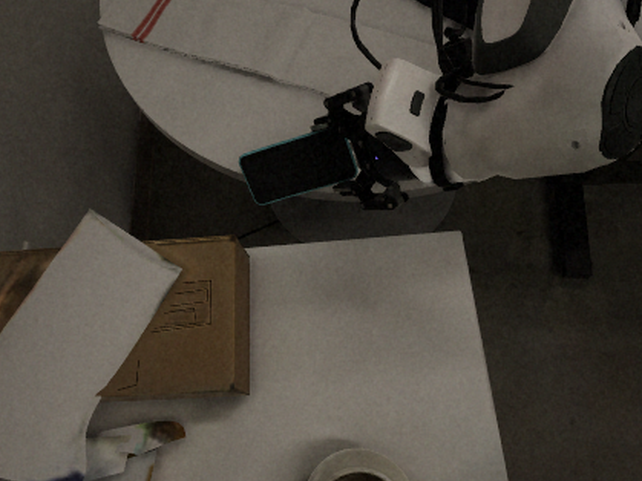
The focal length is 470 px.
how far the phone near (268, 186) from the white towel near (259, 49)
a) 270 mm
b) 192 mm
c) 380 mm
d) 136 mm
a
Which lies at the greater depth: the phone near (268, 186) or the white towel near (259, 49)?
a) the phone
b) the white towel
b
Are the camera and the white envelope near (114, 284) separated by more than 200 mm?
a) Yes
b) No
a
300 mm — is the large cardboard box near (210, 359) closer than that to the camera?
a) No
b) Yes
a
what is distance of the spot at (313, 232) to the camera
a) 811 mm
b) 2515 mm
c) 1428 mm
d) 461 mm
c
